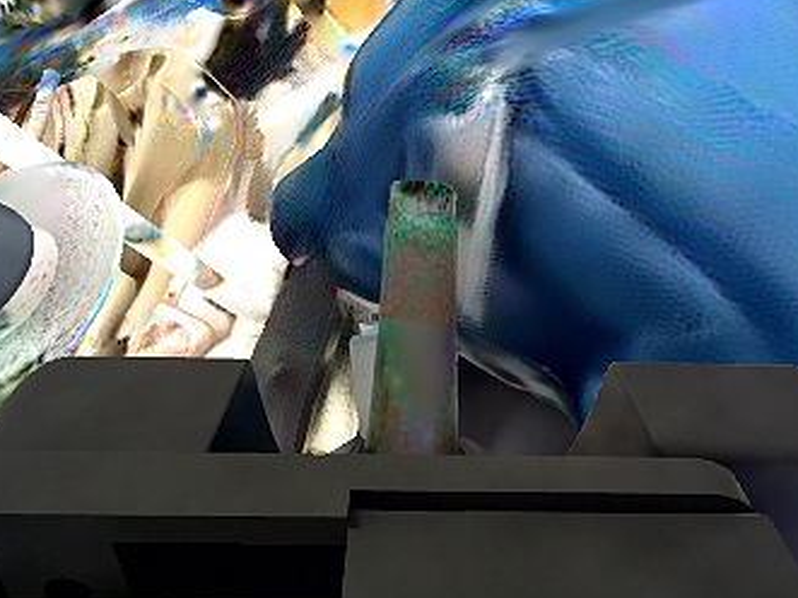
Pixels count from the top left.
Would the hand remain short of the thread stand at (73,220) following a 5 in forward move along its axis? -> No.
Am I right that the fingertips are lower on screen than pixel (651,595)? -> No.
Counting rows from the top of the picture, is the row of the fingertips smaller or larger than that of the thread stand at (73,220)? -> Larger.
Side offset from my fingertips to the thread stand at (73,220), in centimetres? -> 13.2 cm to the left.
